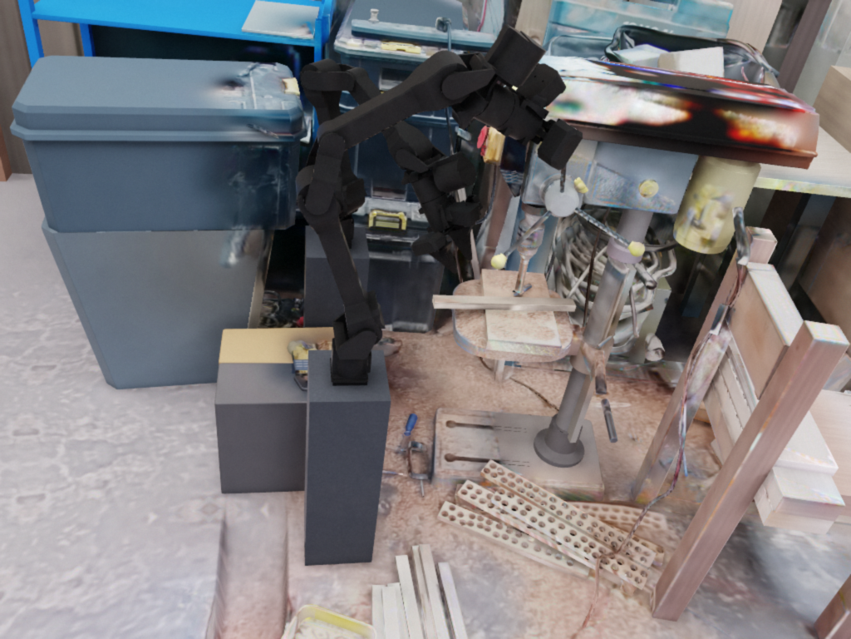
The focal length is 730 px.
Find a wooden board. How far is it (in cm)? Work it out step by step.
Position in the image: (519, 333)
Endpoints: (485, 332), (558, 333)
Apparent size = sqrt((558 - 485)^2 + (333 - 332)^2) = 73 px
Physical size: about 15.2 cm
Distance from the camera = focal length * physical size / apparent size = 730 * 15.2 / 73 = 152.0 cm
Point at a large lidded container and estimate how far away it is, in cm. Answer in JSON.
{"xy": [187, 157], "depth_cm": 152.9}
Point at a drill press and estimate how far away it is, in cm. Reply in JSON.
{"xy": [637, 157], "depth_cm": 128.5}
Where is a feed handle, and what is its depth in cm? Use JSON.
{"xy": [565, 194], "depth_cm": 128.1}
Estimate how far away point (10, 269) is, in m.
2.211
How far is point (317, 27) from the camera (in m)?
1.763
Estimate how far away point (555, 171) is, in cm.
131.6
